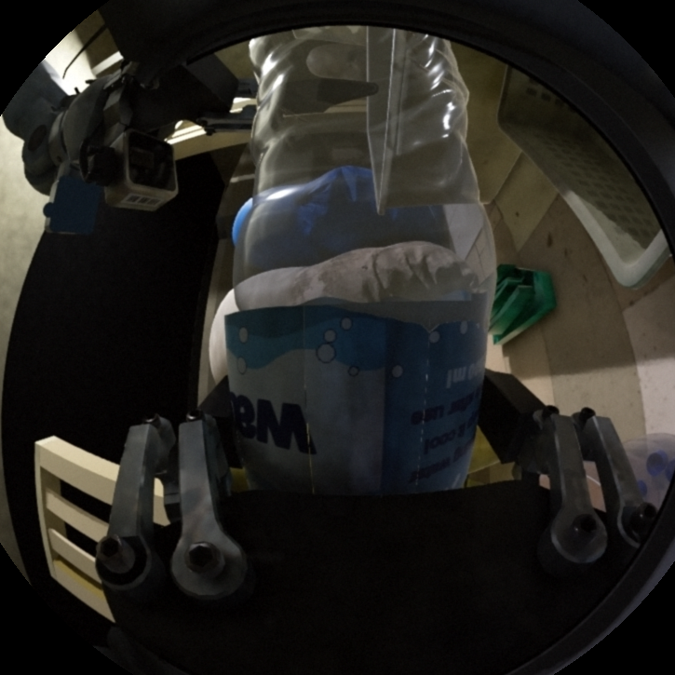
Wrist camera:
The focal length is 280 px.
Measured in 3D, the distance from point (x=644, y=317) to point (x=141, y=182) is 50.8 cm.
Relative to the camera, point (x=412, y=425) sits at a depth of 6.0 cm.
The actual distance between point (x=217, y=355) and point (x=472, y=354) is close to 89.9 cm.
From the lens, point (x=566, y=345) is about 37.3 cm away.
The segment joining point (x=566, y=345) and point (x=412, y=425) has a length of 49.5 cm.
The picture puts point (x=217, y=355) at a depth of 85.3 cm.
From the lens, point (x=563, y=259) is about 36.1 cm away.
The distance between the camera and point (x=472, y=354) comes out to 6.4 cm.
